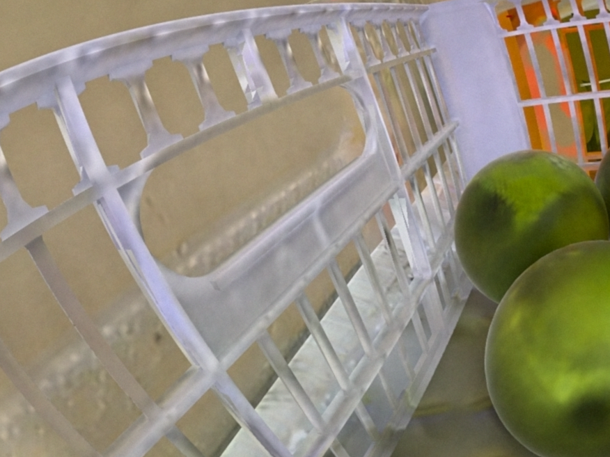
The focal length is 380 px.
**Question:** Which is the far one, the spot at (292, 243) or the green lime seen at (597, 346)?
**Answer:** spot at (292, 243)

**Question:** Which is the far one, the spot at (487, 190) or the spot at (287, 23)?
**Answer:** spot at (487, 190)

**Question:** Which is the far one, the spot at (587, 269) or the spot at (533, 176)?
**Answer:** spot at (533, 176)

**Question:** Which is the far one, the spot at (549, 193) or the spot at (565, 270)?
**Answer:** spot at (549, 193)

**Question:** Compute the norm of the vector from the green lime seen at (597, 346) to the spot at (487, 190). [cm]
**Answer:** 7.2

